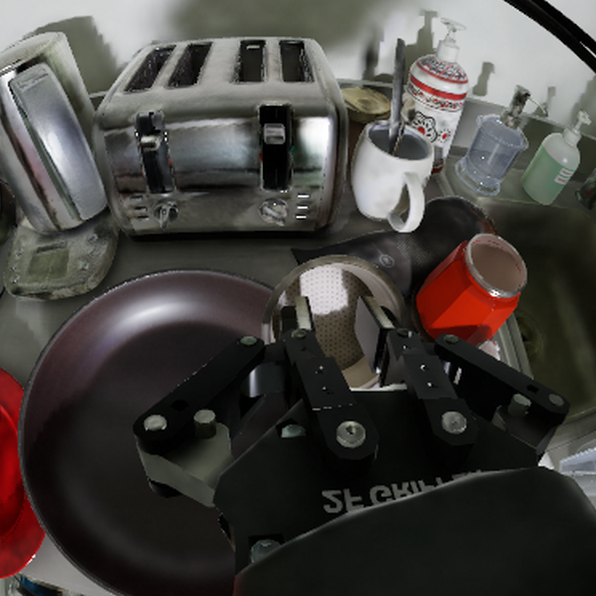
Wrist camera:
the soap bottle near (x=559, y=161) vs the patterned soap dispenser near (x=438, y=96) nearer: The patterned soap dispenser
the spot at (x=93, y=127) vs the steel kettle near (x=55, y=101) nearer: The steel kettle near (x=55, y=101)
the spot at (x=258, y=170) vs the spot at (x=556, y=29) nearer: The spot at (x=556, y=29)
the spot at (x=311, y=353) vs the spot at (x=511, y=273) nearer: The spot at (x=311, y=353)
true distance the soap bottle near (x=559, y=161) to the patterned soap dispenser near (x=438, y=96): 10.8 inches
